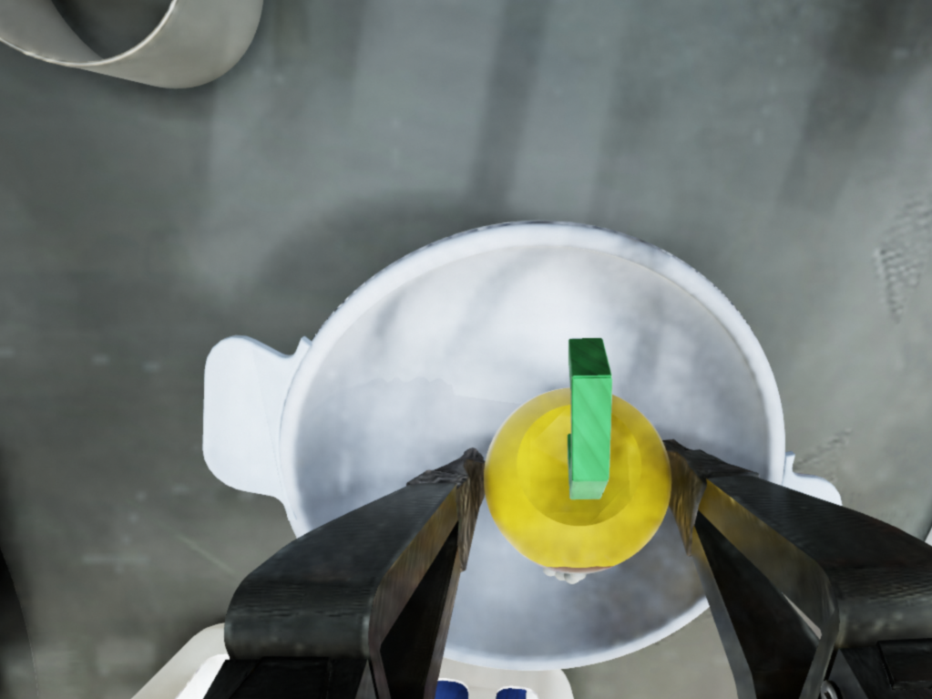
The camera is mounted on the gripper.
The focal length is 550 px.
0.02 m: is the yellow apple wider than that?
yes
